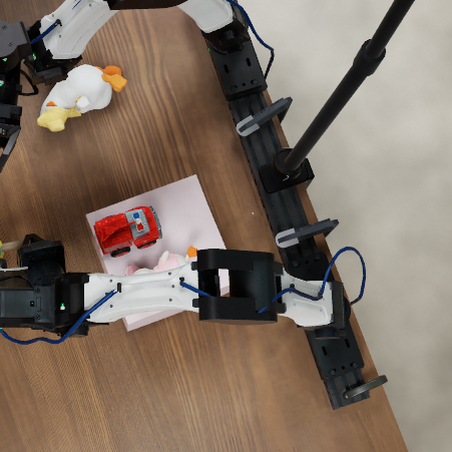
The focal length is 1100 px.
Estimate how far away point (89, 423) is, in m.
1.755
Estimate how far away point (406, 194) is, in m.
2.655
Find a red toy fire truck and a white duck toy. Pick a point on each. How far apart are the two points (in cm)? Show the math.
Red toy fire truck: at (140, 229), depth ≈ 166.1 cm
White duck toy: at (68, 101), depth ≈ 180.9 cm
Offset across the image ≈ 24.7 cm
Depth offset = 180.9 − 166.1 = 14.8 cm
Straight-line distance = √(offset across the image² + depth offset²) = √(24.7² + 14.8²) = 28.8 cm
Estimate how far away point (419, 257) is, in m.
2.626
